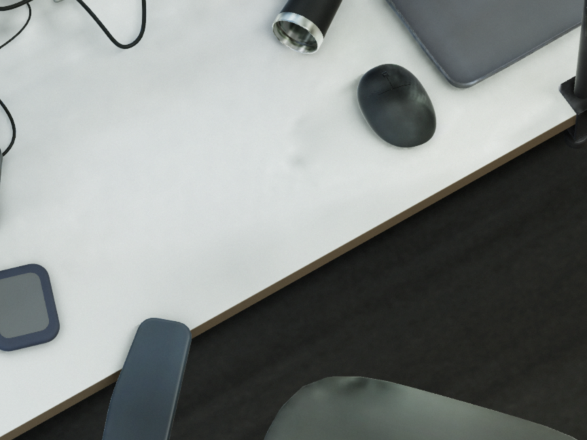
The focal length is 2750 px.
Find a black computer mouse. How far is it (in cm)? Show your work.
Pixel: (390, 104)
Edges: (373, 67), (418, 145)
Size in pixels = sqrt((418 - 373)^2 + (145 - 67)^2) = 90 px
Actual size: about 12.7 cm
Depth = focal length * actual size / size in pixels = 2750 * 12.7 / 90 = 388.1 cm
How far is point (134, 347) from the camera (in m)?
3.707
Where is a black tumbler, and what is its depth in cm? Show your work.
Pixel: (301, 22)
Edges: (282, 8), (327, 29)
Size in pixels = sqrt((327 - 282)^2 + (29 - 8)^2) = 50 px
Actual size: about 7.0 cm
Depth = focal length * actual size / size in pixels = 2750 * 7.0 / 50 = 385.0 cm
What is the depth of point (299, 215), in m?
3.804
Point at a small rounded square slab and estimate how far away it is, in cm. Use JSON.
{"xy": [24, 293], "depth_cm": 376.3}
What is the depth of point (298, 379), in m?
4.501
